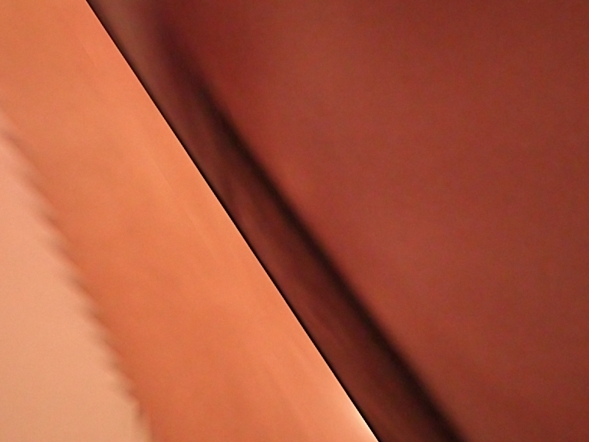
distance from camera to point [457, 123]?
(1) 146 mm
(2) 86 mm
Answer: (1) 146 mm
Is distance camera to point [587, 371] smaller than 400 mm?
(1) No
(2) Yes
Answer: (2) Yes
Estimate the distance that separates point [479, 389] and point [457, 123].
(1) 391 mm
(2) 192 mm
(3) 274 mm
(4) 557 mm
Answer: (3) 274 mm
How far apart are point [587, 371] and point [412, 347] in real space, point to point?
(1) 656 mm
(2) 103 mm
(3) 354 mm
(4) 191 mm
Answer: (4) 191 mm
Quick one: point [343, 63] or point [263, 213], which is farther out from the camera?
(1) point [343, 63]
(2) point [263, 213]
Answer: (2) point [263, 213]
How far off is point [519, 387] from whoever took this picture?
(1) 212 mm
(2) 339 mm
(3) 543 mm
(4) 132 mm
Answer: (1) 212 mm
